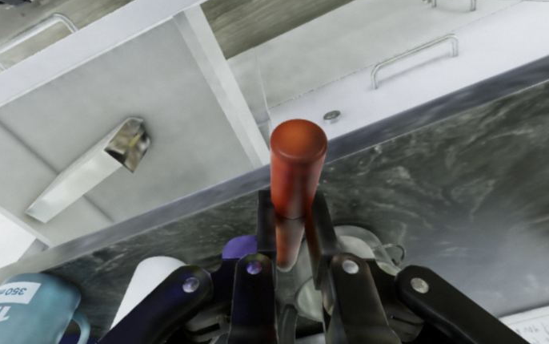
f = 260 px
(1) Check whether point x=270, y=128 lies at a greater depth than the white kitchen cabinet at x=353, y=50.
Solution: No
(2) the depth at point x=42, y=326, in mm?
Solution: 265
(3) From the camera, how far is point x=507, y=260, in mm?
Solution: 382
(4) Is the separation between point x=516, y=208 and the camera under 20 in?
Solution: Yes
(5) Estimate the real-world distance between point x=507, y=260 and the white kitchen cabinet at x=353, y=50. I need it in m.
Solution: 0.414
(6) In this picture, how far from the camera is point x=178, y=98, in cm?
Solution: 37.0
